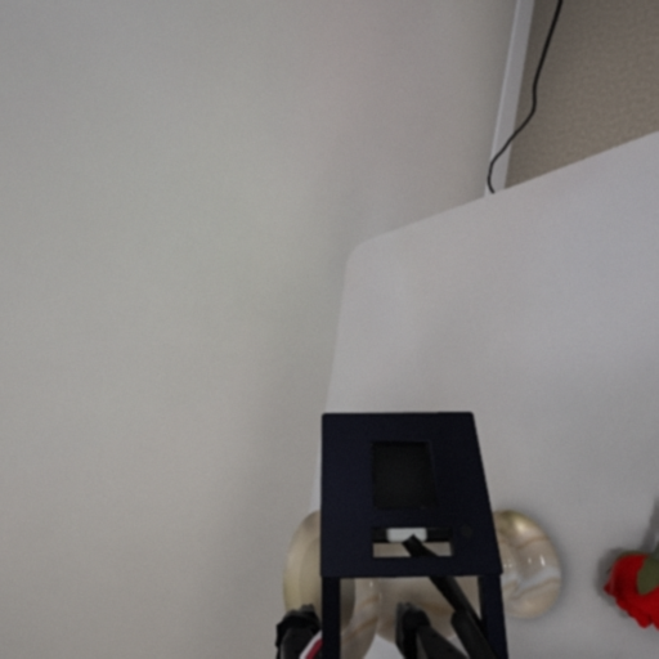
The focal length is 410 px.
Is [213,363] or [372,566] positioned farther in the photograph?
[213,363]

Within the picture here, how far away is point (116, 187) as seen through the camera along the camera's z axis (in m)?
0.69

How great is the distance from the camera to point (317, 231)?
0.94 m

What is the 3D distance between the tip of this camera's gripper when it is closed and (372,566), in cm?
10.3

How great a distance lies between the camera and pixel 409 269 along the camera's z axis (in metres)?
0.52

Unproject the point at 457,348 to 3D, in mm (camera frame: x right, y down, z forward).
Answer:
(133, 19, 431)

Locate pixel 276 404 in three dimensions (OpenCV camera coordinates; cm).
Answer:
(-11.3, 15.9, 87.8)

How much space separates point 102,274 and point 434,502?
0.71 meters

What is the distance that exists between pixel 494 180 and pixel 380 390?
1135 mm

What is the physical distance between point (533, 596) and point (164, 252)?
27.77 inches

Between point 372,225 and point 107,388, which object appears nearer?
point 107,388

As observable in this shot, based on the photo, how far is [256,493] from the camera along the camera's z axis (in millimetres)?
850

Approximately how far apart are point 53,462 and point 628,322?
75.9 centimetres

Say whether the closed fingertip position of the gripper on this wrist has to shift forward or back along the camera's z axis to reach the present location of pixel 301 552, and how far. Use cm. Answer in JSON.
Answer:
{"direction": "forward", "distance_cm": 5.5}

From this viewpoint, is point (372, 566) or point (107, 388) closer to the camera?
point (372, 566)

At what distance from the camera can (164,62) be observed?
74.0cm

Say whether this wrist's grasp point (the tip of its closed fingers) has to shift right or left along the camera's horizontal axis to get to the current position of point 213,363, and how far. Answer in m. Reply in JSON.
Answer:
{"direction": "left", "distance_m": 0.234}

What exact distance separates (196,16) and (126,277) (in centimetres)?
51.1

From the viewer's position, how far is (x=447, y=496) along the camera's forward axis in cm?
11.1

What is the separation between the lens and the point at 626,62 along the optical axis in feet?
3.91

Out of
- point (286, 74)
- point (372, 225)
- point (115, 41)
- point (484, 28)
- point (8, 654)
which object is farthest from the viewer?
point (484, 28)

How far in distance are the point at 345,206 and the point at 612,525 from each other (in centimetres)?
84.0

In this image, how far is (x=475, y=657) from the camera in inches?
3.81

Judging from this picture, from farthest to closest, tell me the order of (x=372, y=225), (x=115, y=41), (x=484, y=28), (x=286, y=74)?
(x=484, y=28) > (x=372, y=225) > (x=286, y=74) > (x=115, y=41)

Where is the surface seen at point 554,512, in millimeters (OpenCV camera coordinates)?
(174, 142, 321)

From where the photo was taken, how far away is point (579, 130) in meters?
1.24

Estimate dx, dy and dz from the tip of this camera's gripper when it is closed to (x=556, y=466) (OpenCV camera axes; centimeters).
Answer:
(16.9, -1.7, 14.7)
